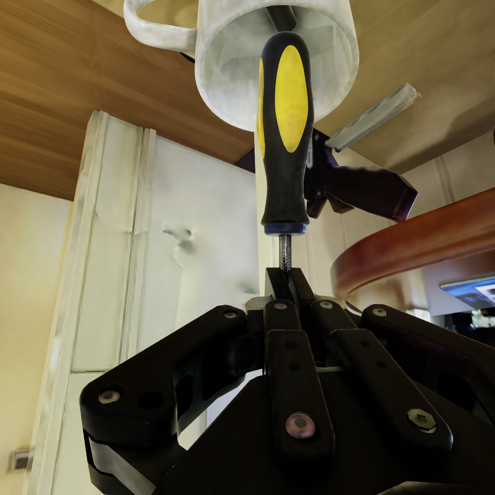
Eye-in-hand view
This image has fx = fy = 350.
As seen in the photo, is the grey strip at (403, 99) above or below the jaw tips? Above
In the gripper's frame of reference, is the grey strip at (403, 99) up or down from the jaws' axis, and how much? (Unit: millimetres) Up: 96 mm
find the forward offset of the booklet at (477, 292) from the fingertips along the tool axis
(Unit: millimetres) 157 mm
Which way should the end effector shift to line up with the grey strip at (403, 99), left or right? Right
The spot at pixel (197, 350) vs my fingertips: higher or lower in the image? Lower
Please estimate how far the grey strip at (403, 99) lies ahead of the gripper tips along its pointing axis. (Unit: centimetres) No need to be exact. 18 cm
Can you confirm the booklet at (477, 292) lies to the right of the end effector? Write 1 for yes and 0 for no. 1
